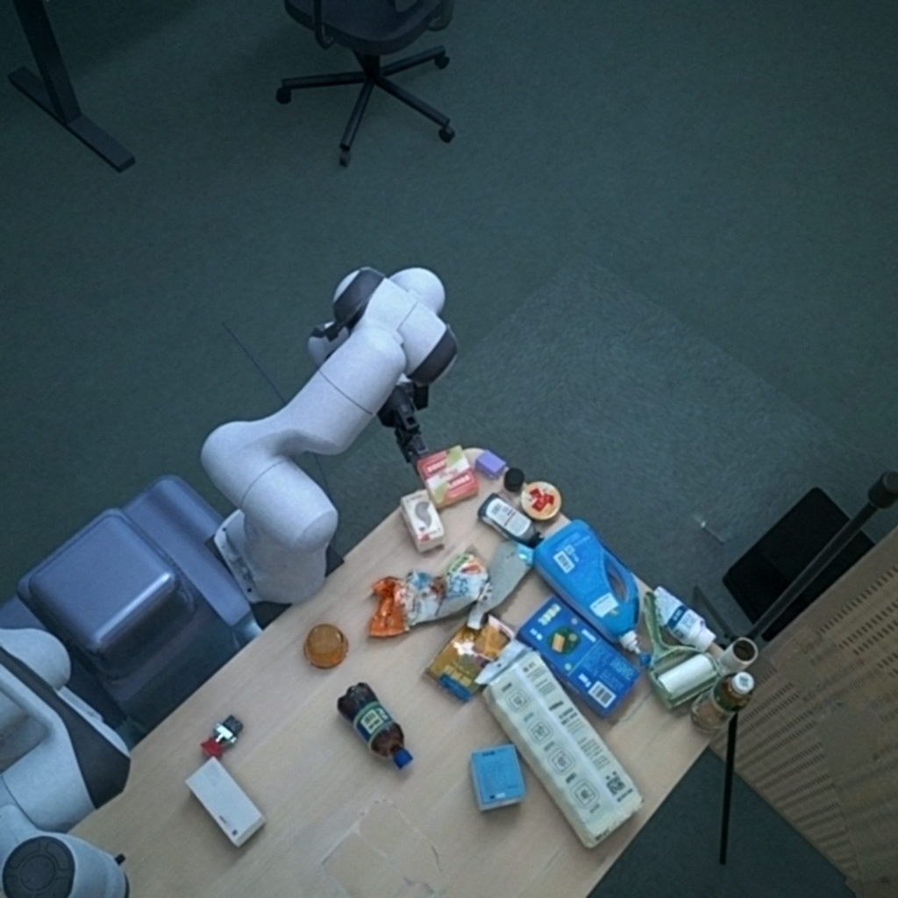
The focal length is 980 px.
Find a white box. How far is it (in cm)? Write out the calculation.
Pixel: (218, 797)
Edge pixels: (198, 769), (251, 833)
Size in the image = sqrt((251 - 198)^2 + (833 - 769)^2) = 83 px
Physical size: about 13.4 cm
Distance = focal length * physical size / size in the image = 980 * 13.4 / 83 = 158.2 cm
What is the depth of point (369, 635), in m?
1.777
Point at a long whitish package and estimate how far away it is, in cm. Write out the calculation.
Pixel: (524, 689)
Edge pixels: (496, 656), (617, 826)
Size in the image = sqrt((617 - 496)^2 + (826 - 656)^2) = 209 px
Physical size: about 34.0 cm
Distance = focal length * physical size / size in the image = 980 * 34.0 / 209 = 159.4 cm
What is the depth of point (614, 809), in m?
1.586
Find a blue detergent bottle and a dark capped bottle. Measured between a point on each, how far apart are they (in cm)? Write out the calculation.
Blue detergent bottle: at (557, 558), depth: about 178.9 cm
Dark capped bottle: at (505, 515), depth: about 186.3 cm
Gap in the image plane: about 11.6 cm
Depth gap = 186.3 - 178.9 = 7.4 cm
Total distance = sqrt(gap in the image plane^2 + depth gap^2) = sqrt(11.6^2 + 7.4^2) = 13.8 cm
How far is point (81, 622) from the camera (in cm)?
173.1
